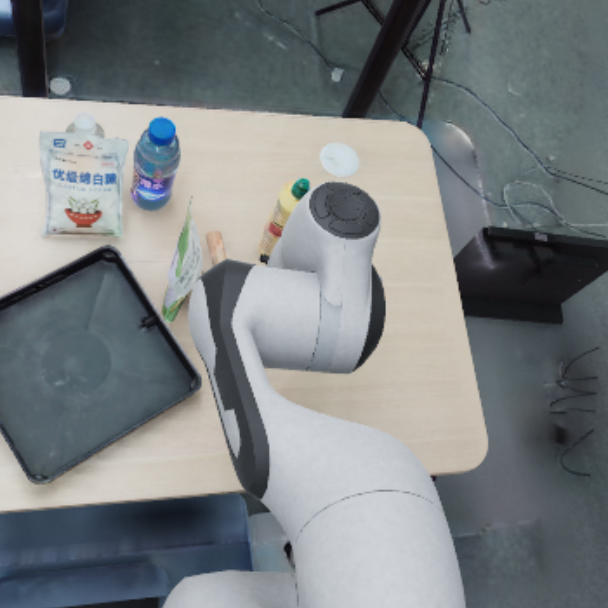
what's the real distance the black panel at (541, 266) to the black tray at (28, 348)
Just about 4.4 feet.
does the camera sit more than 7 feet from the black tray at (28, 348)
Return a boolean.
false
Give me the range from the camera to the white round disc at (336, 162).
I'd say 4.8 feet.
distance camera the black panel at (541, 266)
I'd say 6.8 feet.
Using depth, how far is the white round disc at (336, 162) from the spot at pixel (98, 141)?
Around 1.5 feet.
Distance between the spot at pixel (419, 273) and the spot at pixel (183, 478) please
~1.8 feet
